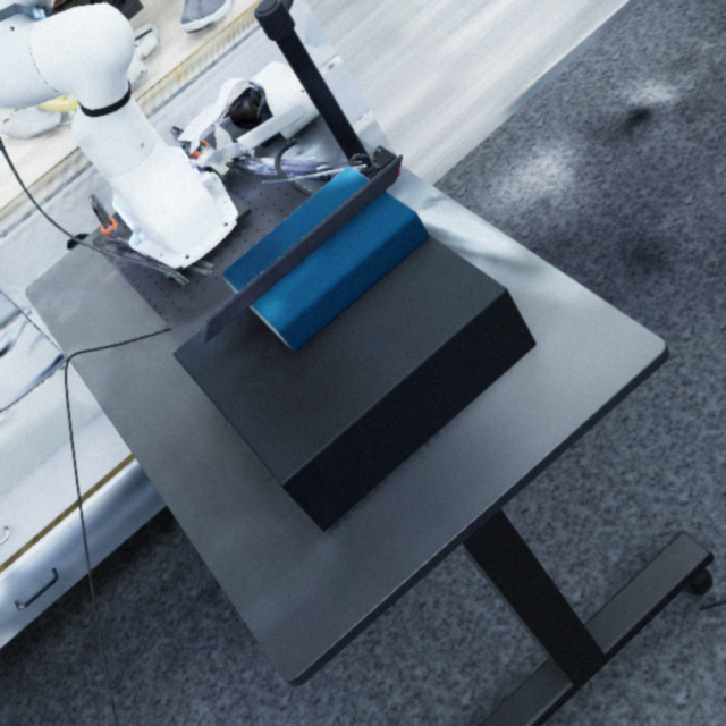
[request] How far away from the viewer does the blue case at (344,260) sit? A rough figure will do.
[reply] 5 ft
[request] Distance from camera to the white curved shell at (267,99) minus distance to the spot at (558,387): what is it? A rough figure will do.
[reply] 2 ft
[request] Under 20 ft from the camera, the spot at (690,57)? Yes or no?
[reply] yes
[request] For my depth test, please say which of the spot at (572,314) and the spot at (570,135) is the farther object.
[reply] the spot at (570,135)
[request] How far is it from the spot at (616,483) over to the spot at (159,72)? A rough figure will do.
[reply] 4 ft
